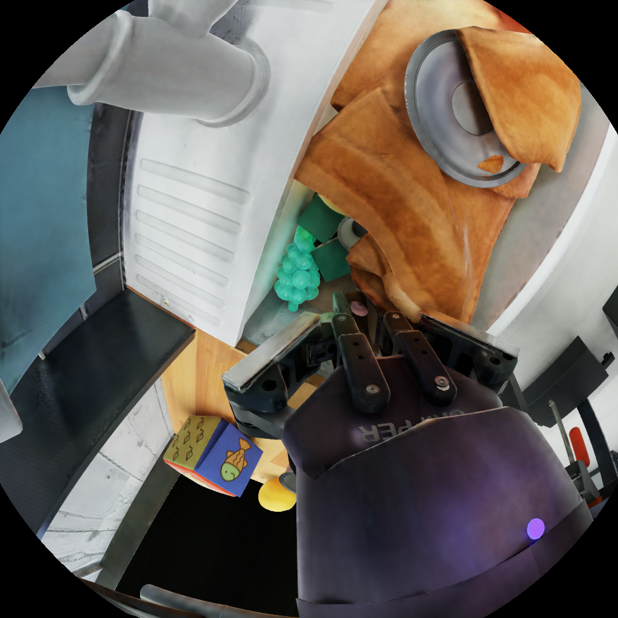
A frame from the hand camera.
**I'm trying to tell which is farther from the camera, pixel <136, 219> or the plush cube at <206, 440>.**
the plush cube at <206, 440>

**So how far is pixel <308, 440> from the faucet at <188, 66> (centimeters)? Roughly is fine.**
12cm

**Range to the green toy at <296, 271> (centimeters)? Roughly is fine.**
21cm

**Pixel <385, 172> or pixel <128, 400>, farther from camera?**
pixel <128, 400>

**Now find how far the green toy at <296, 271> is from the plush cube at <206, 440>. (Unit: centimeters) Roughly is fine.**
20cm

**Could you estimate how far the faucet at <188, 66> is from the camera (centimeters)? Roughly is fine.**
4cm

**Let me know whether pixel <198, 400> is farther from the camera than 60cm.**
nope

**Is pixel <162, 285> or pixel <308, 440> the nearer one?**
pixel <308, 440>

